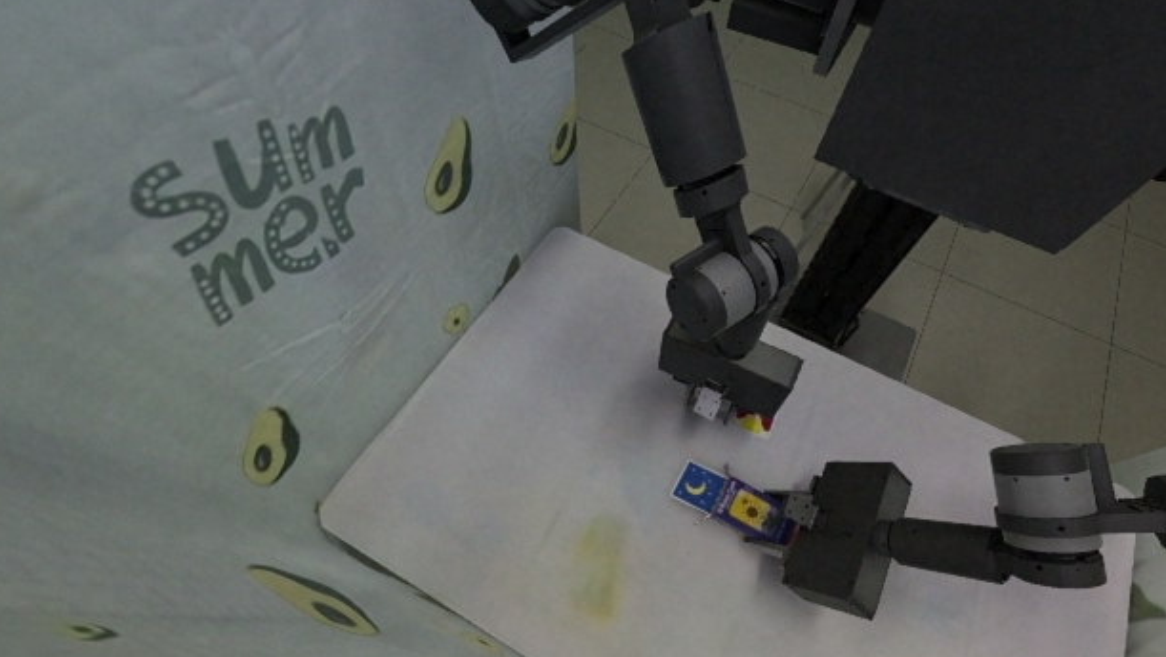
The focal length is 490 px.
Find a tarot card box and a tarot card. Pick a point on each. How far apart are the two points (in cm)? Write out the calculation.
Tarot card box: pixel (764, 524), depth ≈ 63.2 cm
Tarot card: pixel (701, 491), depth ≈ 66.4 cm
Gap in the image plane ≈ 8.4 cm
Depth gap = 66.4 − 63.2 = 3.2 cm
Distance = √(gap in the image plane² + depth gap²) = √(8.4² + 3.2²) = 9.0 cm
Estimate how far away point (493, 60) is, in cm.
53.8
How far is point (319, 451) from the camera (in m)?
0.596
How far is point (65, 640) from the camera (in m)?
0.159
